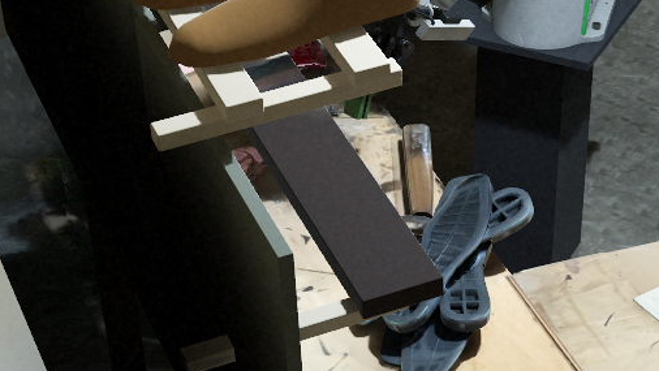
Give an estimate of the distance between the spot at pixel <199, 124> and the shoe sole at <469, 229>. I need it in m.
0.61
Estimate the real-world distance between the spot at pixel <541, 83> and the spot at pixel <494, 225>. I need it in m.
0.67
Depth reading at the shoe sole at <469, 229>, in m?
2.24
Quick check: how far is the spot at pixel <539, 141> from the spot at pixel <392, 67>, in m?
1.21
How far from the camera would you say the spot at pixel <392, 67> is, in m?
1.75
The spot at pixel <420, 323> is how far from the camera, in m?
2.16
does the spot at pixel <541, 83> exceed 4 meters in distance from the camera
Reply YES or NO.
NO.
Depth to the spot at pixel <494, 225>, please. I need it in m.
2.25
